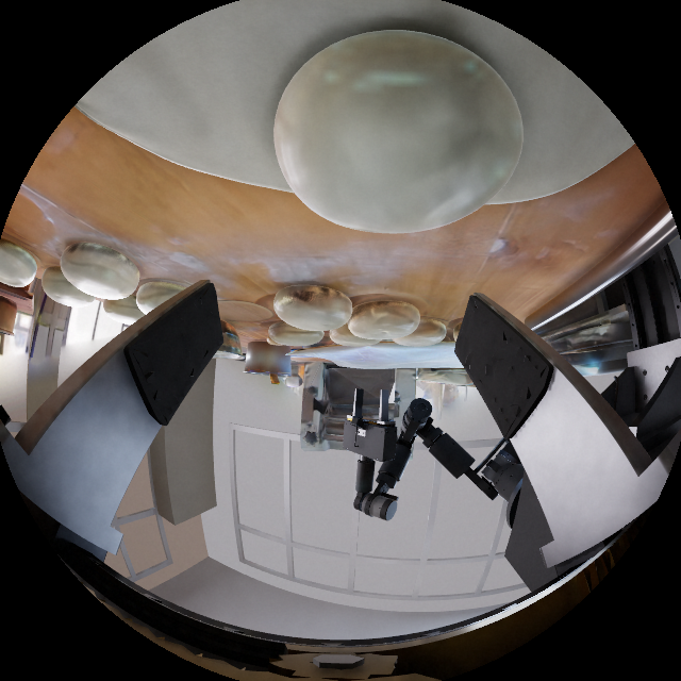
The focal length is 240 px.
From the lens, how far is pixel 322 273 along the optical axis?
0.235 m

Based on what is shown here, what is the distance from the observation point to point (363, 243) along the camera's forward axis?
7.06 inches

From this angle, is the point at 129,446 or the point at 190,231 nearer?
the point at 129,446

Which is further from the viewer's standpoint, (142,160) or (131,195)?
(131,195)

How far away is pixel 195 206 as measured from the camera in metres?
0.127

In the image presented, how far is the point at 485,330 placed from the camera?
0.066 metres

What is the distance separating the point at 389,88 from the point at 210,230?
0.162 m

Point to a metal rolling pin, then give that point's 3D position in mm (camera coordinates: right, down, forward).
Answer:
(557, 306), at (270, -42, 219)

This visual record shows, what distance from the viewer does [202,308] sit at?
0.069 metres

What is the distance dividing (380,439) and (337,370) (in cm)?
57.8

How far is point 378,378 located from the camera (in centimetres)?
108.1

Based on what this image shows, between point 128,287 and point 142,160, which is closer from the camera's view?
point 142,160

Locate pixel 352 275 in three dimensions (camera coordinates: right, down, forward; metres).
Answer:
(0.012, -0.065, 0.236)

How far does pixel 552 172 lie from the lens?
0.238 ft

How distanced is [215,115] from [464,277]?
0.241 metres

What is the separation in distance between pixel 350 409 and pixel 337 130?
1.109 meters

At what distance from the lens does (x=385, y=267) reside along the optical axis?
217 mm

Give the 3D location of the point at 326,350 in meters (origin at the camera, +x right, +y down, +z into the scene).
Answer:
(-0.030, 0.021, 0.512)
